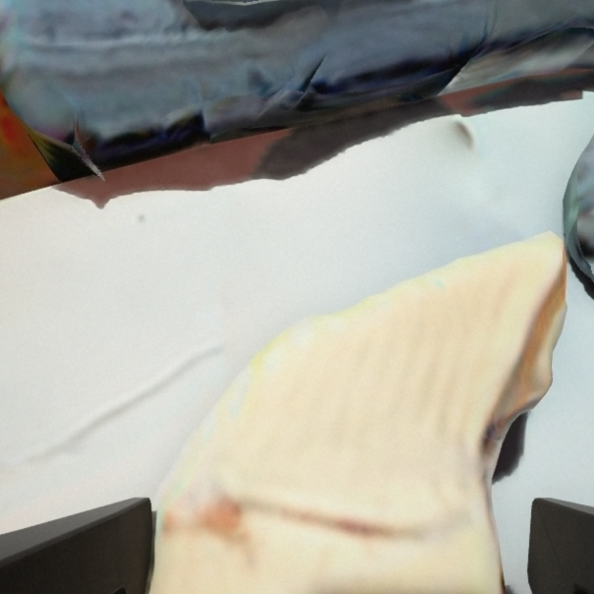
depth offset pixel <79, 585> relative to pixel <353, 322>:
-5 centimetres.
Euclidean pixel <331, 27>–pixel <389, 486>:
11 centimetres.
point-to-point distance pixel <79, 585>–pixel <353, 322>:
6 centimetres.
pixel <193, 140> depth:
19 centimetres.
